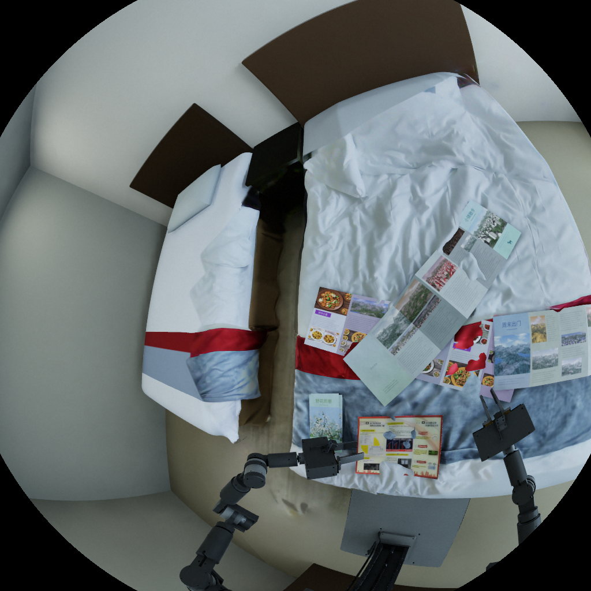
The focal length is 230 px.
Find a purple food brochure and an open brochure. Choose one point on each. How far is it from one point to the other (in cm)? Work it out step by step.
Purple food brochure: pixel (337, 311), depth ≈ 81.9 cm
Open brochure: pixel (517, 354), depth ≈ 43.2 cm
Difference in the image plane ≈ 50.2 cm
Depth difference = 81.9 − 43.2 = 38.7 cm
Total distance = √(difference in the image plane² + depth difference²) = √(50.2² + 38.7²) = 63.4 cm
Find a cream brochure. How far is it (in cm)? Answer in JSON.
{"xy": [376, 448], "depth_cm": 59.9}
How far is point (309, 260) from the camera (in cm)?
98.5
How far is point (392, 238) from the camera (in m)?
0.761
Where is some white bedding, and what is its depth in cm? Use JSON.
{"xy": [460, 148], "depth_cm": 61.0}
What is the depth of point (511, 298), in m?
0.483
